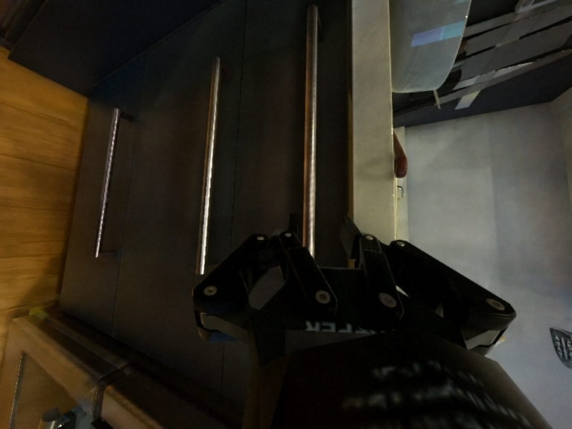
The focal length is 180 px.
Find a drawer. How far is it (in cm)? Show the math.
Position in the image: (188, 141)
Opposite edges: (166, 365), (188, 25)
Size in the image = sqrt((188 - 166)^2 + (365 - 25)^2) = 341 px
True size: about 65.5 cm
Depth = focal length * true size / size in the image = 180 * 65.5 / 341 = 34.6 cm
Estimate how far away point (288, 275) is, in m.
0.105
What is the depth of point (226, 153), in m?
0.301
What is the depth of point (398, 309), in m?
0.070
